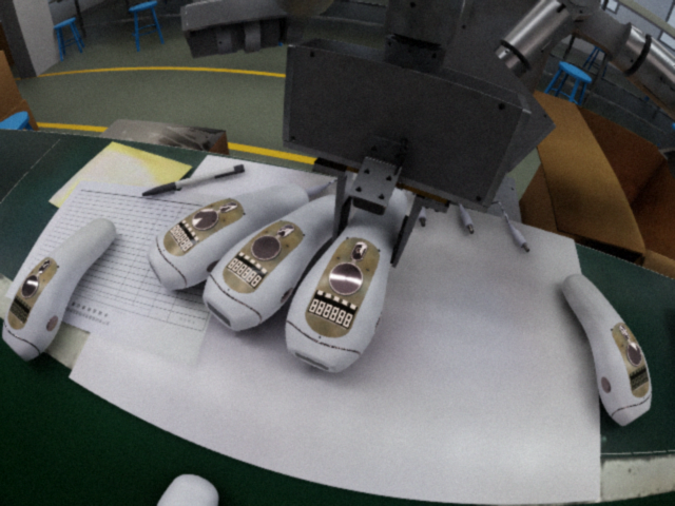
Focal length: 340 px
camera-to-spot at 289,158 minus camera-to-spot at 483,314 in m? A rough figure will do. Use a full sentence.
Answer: The depth offset of the spot at 289,158 relative to the spot at 483,314 is 1.28 meters.
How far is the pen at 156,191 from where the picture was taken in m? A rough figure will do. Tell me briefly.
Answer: The depth of the pen at 156,191 is 0.40 meters.
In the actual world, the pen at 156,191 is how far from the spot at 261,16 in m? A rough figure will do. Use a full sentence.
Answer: A straight line from the pen at 156,191 to the spot at 261,16 would be 0.26 meters long.
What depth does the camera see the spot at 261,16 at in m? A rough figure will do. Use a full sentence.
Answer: The spot at 261,16 appears at a camera distance of 0.33 meters.
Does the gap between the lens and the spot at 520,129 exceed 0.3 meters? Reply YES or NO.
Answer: NO
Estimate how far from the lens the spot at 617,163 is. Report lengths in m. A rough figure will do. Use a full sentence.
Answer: From the lens, the spot at 617,163 is about 0.78 meters away.
